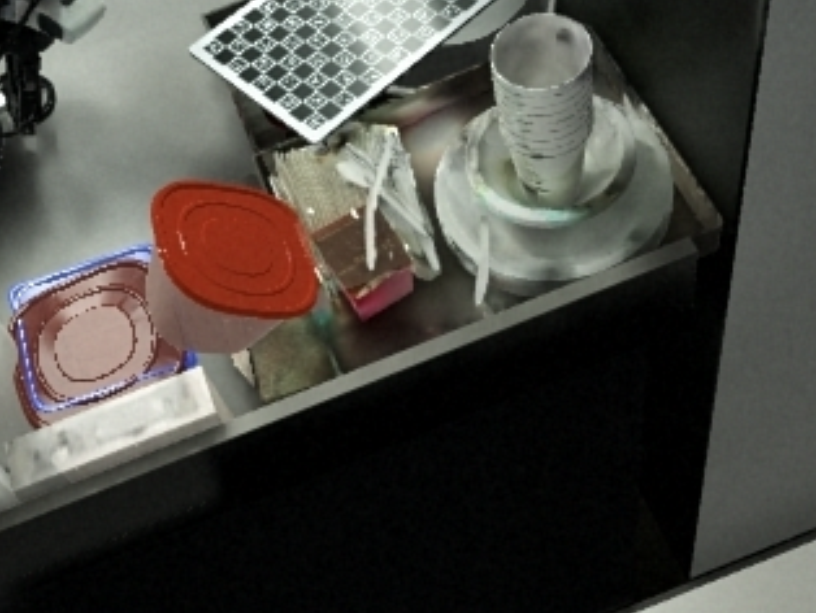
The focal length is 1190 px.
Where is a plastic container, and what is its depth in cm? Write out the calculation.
Location: (185, 333)
Edges: (145, 279), (248, 347)
Size in the image = sqrt((248 - 145)^2 + (347 - 279)^2) = 123 px
Physical size: about 11.6 cm
Depth = focal length * physical size / size in the image = 1190 * 11.6 / 123 = 112.2 cm
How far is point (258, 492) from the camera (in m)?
1.152
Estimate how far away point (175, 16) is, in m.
1.494
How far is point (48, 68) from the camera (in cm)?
149.1
